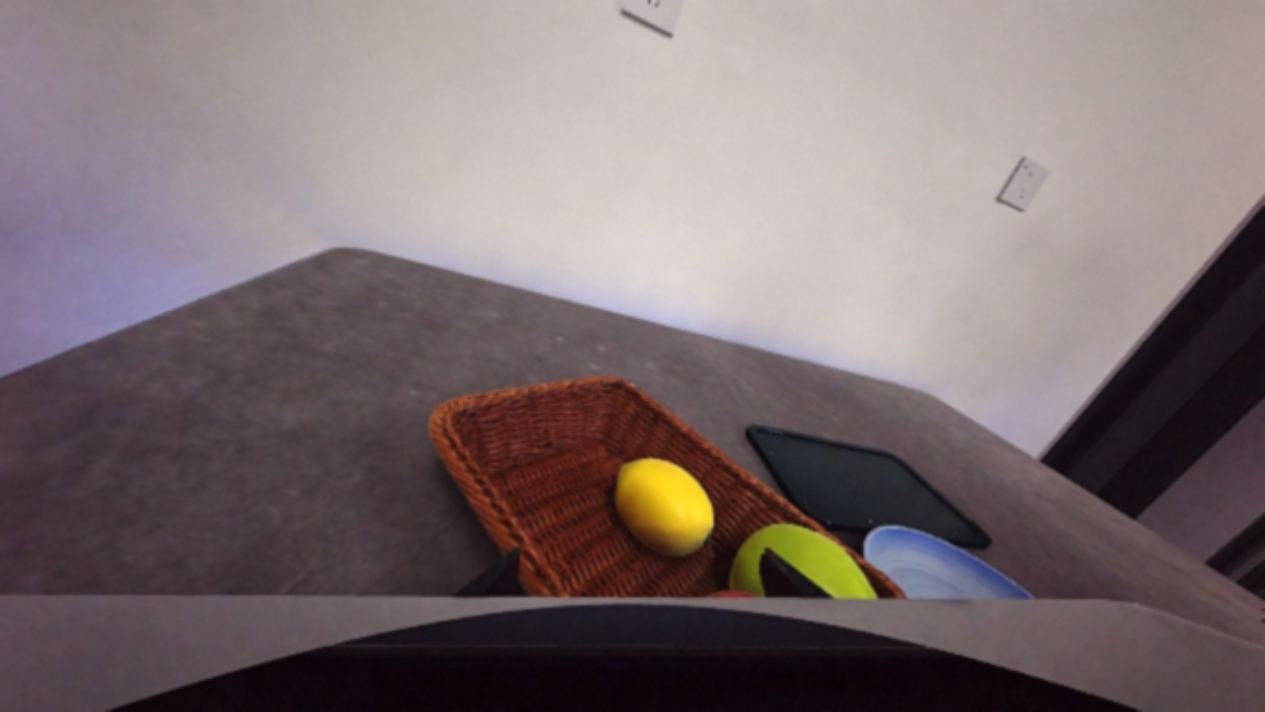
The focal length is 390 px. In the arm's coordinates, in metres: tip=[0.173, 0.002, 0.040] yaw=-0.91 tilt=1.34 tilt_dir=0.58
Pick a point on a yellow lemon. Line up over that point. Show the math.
Yellow lemon: pixel (671, 493)
Going straight down, the gripper lands at: (600, 655)
Offset right in the picture ≈ 0.040 m
Offset up in the picture ≈ 0.102 m
Picture right, in the arm's axes = (cos(yaw), sin(yaw)) = (cos(-0.91), sin(-0.91)) = (0.614, -0.790)
Picture up, in the arm's axes = (-sin(yaw), cos(yaw)) = (0.790, 0.614)
Move = offset right * picture right + offset up * picture up = 0.040 * (0.614, -0.790) + 0.102 * (0.790, 0.614) = (0.105, 0.031) m
New position = tip + move = (0.173, 0.002) + (0.105, 0.031) = (0.278, 0.033) m
Distance to move = sqrt(0.105^2 + 0.031^2) = 0.109 m
Lined up before moving (within 0.02 m)? 0.109 >= 0.02, so no
